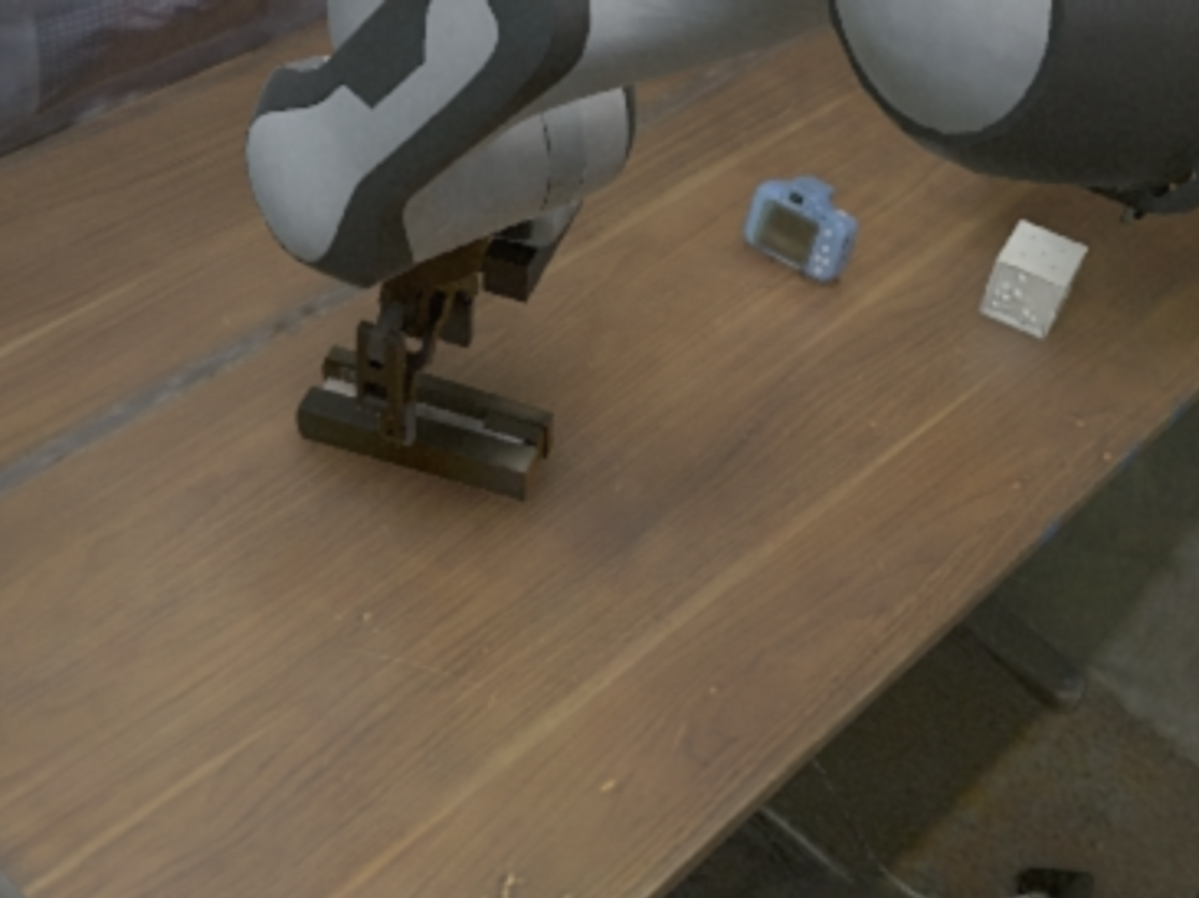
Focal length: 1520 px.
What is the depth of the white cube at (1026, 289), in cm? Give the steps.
Actual span ≈ 7.2 cm
Edge pixels: (1012, 324), (1051, 233)
Span in the image = √((1051 - 1012)² + (324 - 233)²) = 99 px
Depth = focal length · actual span / span in the image = 1520 · 7.2 / 99 = 110.5 cm
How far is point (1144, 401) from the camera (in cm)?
109.6
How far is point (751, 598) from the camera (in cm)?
94.3
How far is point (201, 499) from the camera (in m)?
0.943
